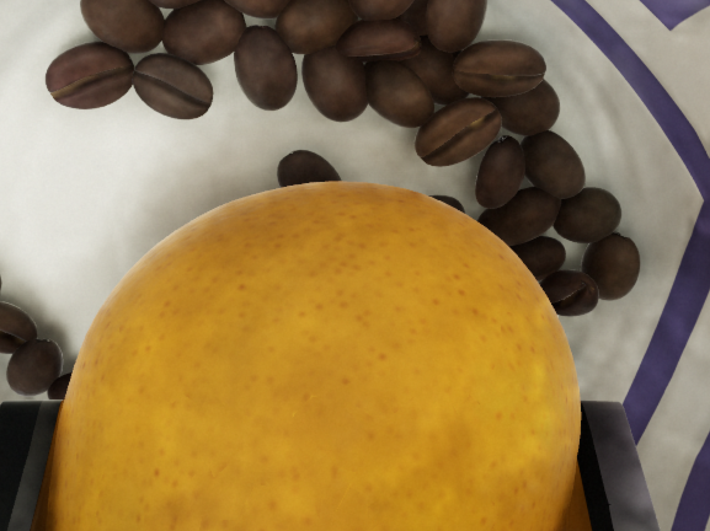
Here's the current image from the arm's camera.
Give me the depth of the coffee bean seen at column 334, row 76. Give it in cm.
13.2 cm
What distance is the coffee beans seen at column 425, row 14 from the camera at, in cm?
12.9 cm
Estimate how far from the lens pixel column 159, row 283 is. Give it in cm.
10.6 cm
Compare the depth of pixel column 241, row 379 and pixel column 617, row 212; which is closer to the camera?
Pixel column 241, row 379
